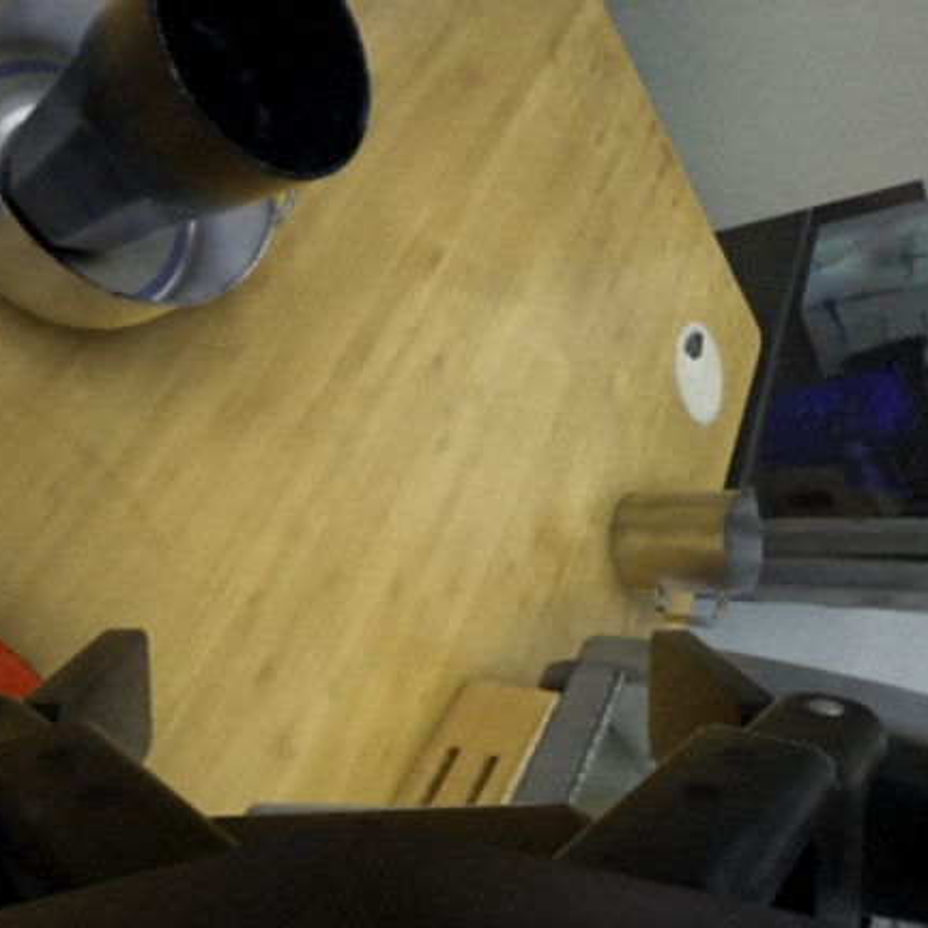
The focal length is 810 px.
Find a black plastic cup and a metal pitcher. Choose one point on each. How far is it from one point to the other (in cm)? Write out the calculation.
Black plastic cup: pixel (218, 104), depth: about 29.2 cm
Metal pitcher: pixel (662, 546), depth: about 56.1 cm
Offset across the image: about 31.1 cm
Depth offset = 56.1 - 29.2 = 26.9 cm
Distance = sqrt(offset across the image^2 + depth offset^2) = sqrt(31.1^2 + 26.9^2) = 41.1 cm
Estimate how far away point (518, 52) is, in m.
0.552
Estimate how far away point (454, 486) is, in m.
0.473
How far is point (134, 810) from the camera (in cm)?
6.2
